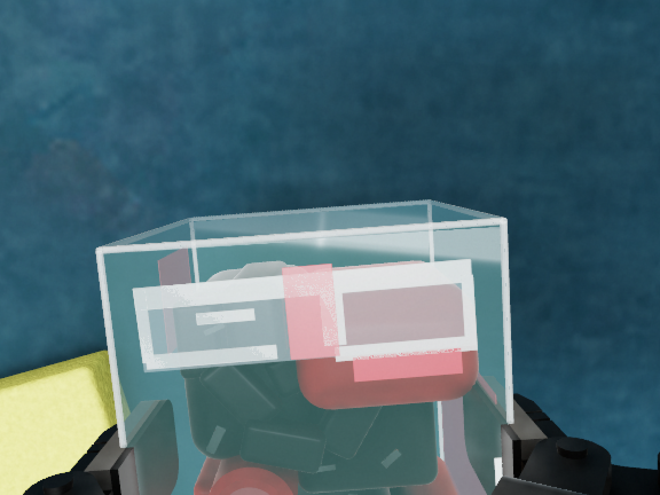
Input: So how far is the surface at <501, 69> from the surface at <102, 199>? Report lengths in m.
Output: roughly 0.178 m
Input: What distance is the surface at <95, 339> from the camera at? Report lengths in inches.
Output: roughly 9.7 in
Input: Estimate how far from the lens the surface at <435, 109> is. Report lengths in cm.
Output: roughly 24.1 cm
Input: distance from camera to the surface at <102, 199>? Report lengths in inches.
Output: roughly 9.4 in
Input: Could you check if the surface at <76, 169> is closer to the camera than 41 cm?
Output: yes
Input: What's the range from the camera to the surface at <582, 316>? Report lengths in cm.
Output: roughly 25.4 cm
